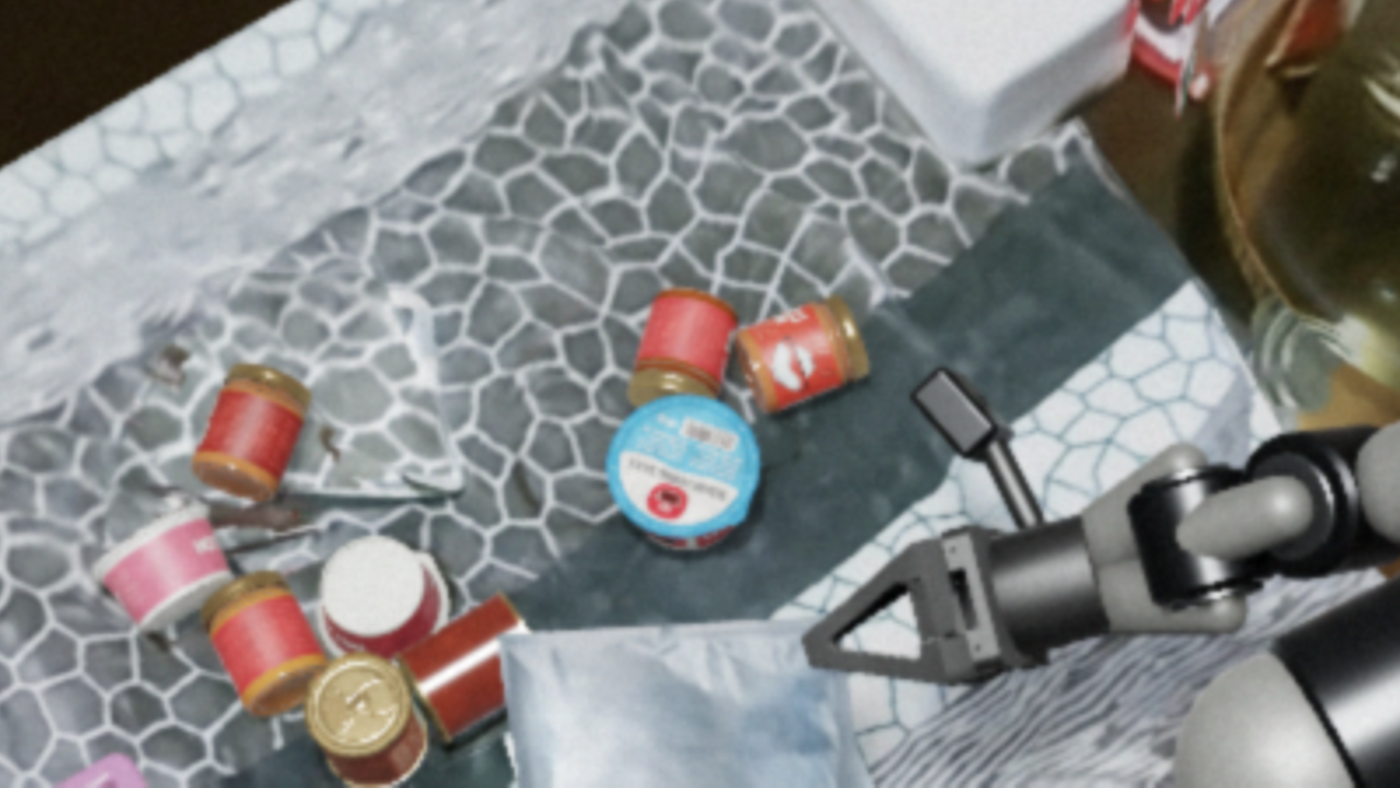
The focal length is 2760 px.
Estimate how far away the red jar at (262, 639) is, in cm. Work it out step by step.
Physical size ≈ 6.8 cm
Endpoints: (241, 596), (297, 707)
Apparent size = √((297 − 241)² + (707 − 596)²) = 124 px
Depth = focal length × physical size ÷ apparent size = 2760 × 6.8 ÷ 124 = 151.4 cm
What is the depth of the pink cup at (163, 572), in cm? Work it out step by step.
Physical size ≈ 6.0 cm
Endpoints: (119, 602), (216, 537)
Apparent size = √((216 − 119)² + (602 − 537)²) = 117 px
Depth = focal length × physical size ÷ apparent size = 2760 × 6.0 ÷ 117 = 141.5 cm
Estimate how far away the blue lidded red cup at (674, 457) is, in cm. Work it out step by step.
Physical size ≈ 8.4 cm
Endpoints: (630, 413), (738, 521)
Apparent size = √((738 − 630)² + (521 − 413)²) = 153 px
Depth = focal length × physical size ÷ apparent size = 2760 × 8.4 ÷ 153 = 151.5 cm
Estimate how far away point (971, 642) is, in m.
1.227
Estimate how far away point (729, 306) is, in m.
1.518
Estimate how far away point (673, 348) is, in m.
1.494
